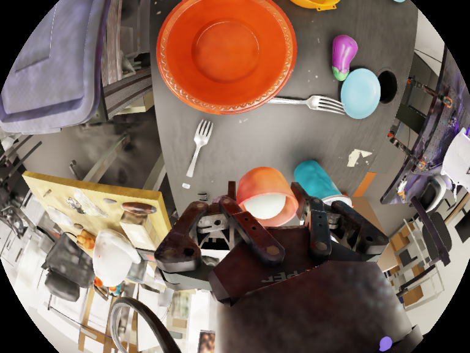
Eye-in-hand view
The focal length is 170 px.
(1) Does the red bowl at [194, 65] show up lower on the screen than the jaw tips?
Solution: No.
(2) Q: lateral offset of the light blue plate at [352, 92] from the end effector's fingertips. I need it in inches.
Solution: My estimate is 7.3 inches right.
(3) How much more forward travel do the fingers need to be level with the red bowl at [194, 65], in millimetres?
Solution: Close to 100 millimetres.
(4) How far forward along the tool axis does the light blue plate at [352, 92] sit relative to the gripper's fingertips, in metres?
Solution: 0.111 metres ahead.
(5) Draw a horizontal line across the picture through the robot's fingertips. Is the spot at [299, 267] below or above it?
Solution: In the picture, the spot at [299, 267] is below the robot's fingertips.
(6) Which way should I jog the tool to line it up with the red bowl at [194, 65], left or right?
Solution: Left, as far as I can tell.
